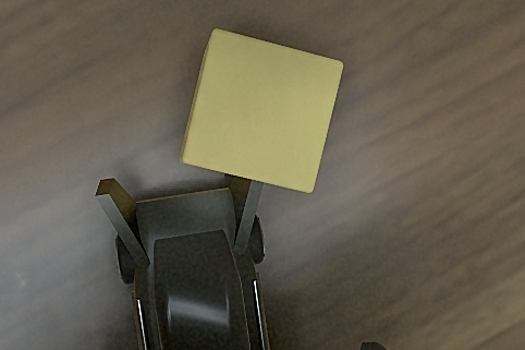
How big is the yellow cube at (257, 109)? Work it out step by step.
True size ≈ 2.6 cm
Edge pixels: (194, 94), (328, 127)
Size in the image = √((328 - 194)² + (127 - 94)²) = 138 px
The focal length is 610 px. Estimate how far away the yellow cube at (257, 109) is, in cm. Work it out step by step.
Depth = focal length · true size / size in the image = 610 · 2.6 / 138 = 11.5 cm
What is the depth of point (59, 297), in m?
0.138
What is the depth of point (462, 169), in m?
0.145
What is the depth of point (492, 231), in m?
0.147
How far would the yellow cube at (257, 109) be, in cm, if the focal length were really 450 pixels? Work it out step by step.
Depth = focal length · true size / size in the image = 450 · 2.6 / 138 = 8.5 cm
